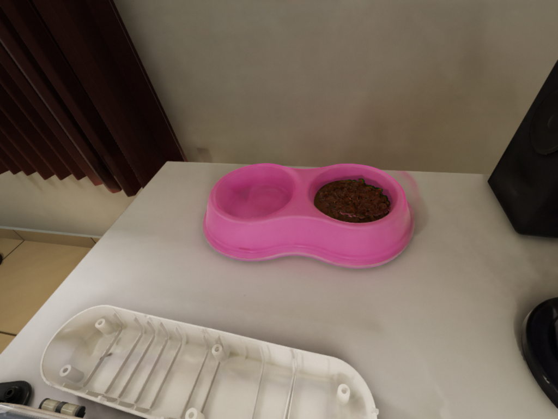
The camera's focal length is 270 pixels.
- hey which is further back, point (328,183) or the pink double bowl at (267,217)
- Between the pink double bowl at (267,217) and point (328,183), the one that lies farther from the camera is point (328,183).
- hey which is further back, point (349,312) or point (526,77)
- Between point (526,77) and point (349,312), the one that lies farther from the camera is point (526,77).
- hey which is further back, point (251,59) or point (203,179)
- Between point (203,179) and point (251,59), the one that lies farther from the camera is point (251,59).
